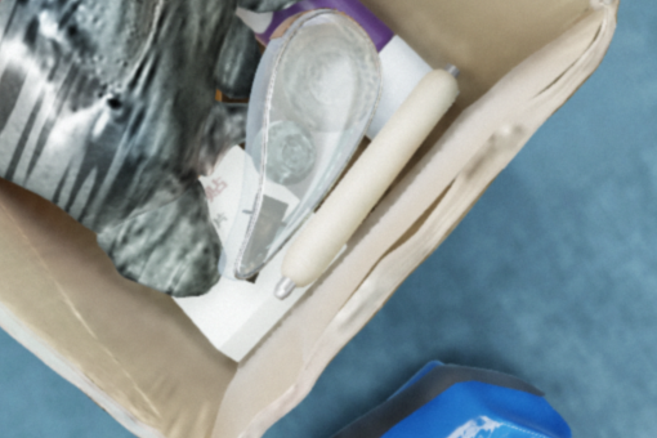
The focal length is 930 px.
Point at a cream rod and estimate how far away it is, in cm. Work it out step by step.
Location: (433, 90)
Opposite edges: (276, 297), (456, 67)
Apparent span = √((456 - 276)² + (297 - 67)²) = 292 px
Real span ≈ 9.5 cm
Depth = focal length × real span / apparent span = 930 × 9.5 / 292 = 30.3 cm
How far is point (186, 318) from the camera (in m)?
0.318
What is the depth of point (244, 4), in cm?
28.5
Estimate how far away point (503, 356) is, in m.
0.344
